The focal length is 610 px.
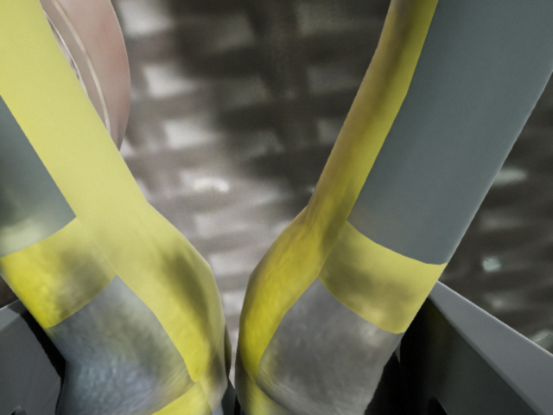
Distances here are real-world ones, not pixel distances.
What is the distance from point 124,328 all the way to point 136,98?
0.11 meters

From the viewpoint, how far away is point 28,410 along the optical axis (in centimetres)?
7.0

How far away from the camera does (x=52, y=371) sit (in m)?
0.08

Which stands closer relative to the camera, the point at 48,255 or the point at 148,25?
the point at 48,255

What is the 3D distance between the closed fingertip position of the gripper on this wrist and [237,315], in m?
0.13

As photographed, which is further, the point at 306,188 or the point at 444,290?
the point at 306,188

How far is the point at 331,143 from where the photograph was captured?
16.9 cm

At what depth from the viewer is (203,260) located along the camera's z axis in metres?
0.07

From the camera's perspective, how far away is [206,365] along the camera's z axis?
0.230ft

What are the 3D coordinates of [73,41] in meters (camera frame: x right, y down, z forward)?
(-0.035, -0.029, 0.106)

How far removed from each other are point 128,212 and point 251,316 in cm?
1.8

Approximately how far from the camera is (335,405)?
2.61 inches

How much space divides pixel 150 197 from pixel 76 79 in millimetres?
123

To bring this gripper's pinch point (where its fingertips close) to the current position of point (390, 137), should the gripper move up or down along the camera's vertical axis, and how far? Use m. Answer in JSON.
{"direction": "up", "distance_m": 0.021}

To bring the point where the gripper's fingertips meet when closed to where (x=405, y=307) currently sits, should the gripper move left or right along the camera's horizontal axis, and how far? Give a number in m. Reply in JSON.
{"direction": "right", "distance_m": 0.019}

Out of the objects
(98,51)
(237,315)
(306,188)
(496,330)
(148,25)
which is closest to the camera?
(496,330)

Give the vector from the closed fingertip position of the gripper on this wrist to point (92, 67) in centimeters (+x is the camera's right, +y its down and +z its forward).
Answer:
(-2.7, -4.1, 2.8)

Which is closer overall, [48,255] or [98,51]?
[48,255]

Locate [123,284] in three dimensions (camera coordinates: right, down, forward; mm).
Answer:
(-15, 8, 62)

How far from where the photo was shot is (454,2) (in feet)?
0.14

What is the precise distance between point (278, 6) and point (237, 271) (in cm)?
8.7

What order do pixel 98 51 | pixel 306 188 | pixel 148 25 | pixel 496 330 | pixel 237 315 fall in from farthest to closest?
pixel 237 315
pixel 306 188
pixel 148 25
pixel 98 51
pixel 496 330

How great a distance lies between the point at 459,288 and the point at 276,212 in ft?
0.21

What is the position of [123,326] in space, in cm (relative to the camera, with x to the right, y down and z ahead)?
(-1.6, 1.2, 6.3)

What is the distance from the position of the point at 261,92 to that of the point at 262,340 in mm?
105

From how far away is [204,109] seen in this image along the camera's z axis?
164mm

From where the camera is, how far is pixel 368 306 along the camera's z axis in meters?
0.06
